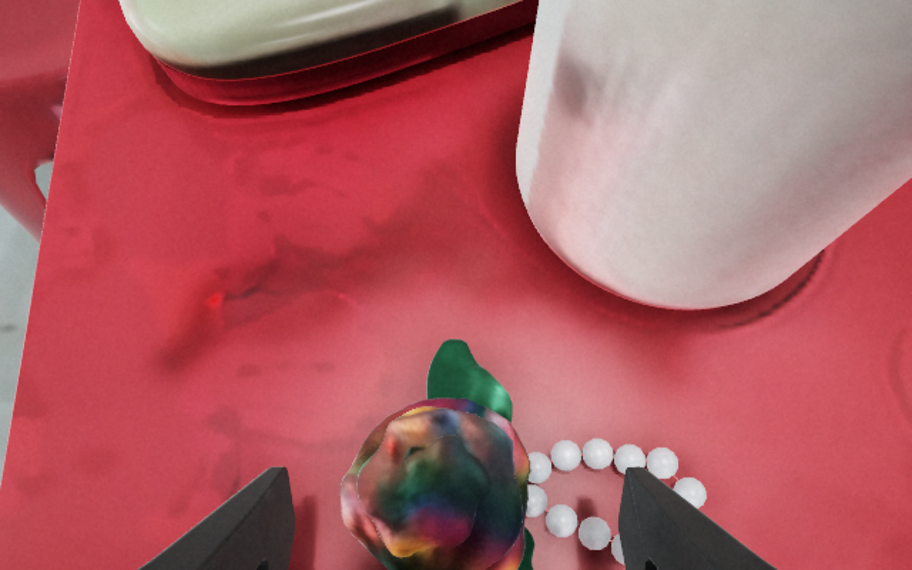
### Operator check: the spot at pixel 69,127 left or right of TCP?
left

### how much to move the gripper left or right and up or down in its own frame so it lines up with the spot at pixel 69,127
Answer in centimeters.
left by 11.3, up by 4.5

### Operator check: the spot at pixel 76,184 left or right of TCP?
left

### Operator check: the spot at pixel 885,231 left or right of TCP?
right

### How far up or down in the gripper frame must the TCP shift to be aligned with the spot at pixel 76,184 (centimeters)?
up by 3.2

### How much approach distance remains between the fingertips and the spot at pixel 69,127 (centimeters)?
10.0

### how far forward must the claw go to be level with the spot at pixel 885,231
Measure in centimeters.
7.4

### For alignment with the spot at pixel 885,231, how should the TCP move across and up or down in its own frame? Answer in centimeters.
right by 11.6, up by 2.2

